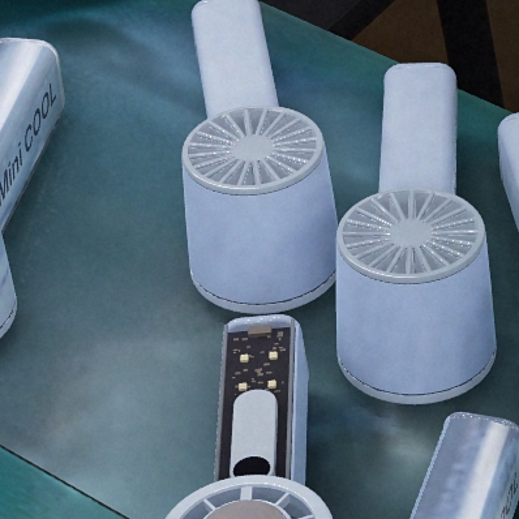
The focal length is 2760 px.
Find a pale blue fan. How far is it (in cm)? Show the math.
Location: (232, 245)
Endpoints: (181, 159), (325, 147)
Size in the image = √((325 - 181)² + (159 - 147)²) = 144 px
Actual size ≈ 5.5 cm
Distance = focal length · actual size / size in the image = 2760 · 5.5 / 144 = 105.4 cm
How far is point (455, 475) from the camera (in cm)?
94.7
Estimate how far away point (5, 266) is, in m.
1.056
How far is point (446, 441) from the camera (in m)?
0.962
